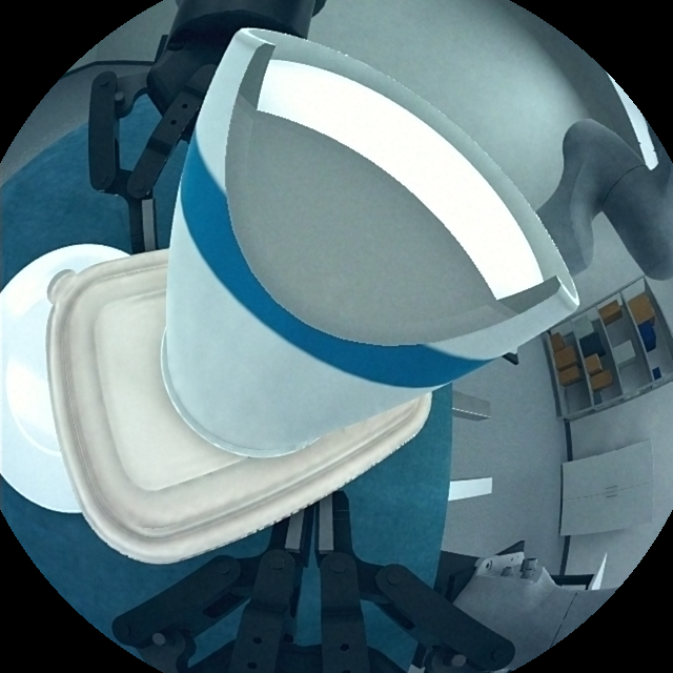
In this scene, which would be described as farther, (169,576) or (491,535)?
(491,535)

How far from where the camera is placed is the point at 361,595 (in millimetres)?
58

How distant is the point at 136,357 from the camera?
68mm

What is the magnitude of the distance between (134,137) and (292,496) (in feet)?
1.50

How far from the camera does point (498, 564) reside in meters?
0.21

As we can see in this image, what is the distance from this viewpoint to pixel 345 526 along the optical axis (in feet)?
0.27

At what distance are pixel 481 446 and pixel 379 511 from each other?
5.166 ft

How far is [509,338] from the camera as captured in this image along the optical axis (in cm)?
1.7

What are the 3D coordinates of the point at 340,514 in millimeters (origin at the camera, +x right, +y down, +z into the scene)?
(1, 72, 88)

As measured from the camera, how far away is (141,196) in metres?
0.08

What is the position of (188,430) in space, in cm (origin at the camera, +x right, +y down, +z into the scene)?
(-4.6, 2.9, 6.8)

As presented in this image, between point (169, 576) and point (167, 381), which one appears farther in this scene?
point (169, 576)

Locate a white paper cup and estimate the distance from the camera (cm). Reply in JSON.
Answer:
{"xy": [358, 203], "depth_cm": 6.3}

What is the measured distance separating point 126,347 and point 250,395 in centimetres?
6.8

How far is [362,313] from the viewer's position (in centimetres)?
8.9

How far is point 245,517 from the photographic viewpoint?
0.07 m

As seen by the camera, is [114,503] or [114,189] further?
[114,189]

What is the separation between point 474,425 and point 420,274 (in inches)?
66.84
